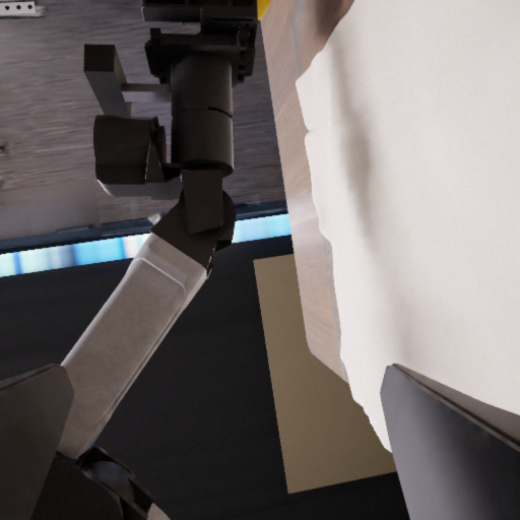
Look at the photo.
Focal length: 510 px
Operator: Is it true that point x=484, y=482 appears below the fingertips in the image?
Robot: yes
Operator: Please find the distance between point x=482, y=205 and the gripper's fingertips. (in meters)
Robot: 0.217 m
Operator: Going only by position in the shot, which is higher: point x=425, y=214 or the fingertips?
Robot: point x=425, y=214
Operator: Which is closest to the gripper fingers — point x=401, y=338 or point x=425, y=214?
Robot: point x=425, y=214
